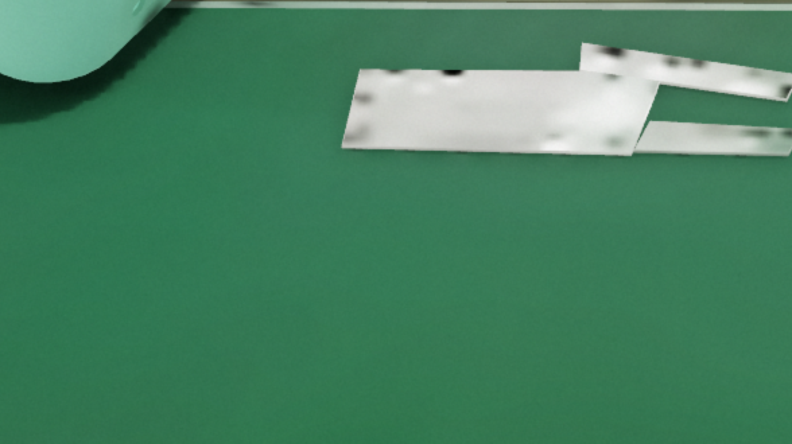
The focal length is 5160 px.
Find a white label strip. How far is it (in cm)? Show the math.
Location: (534, 123)
Endpoints: (351, 107), (647, 114)
Span in the image = √((647 - 351)² + (114 - 107)²) = 296 px
True span ≈ 10.1 cm
Distance from the camera = focal length · true span / span in the image = 5160 · 10.1 / 296 = 176.1 cm
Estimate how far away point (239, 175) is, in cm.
174.4
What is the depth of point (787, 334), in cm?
168.9
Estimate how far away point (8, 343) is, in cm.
168.8
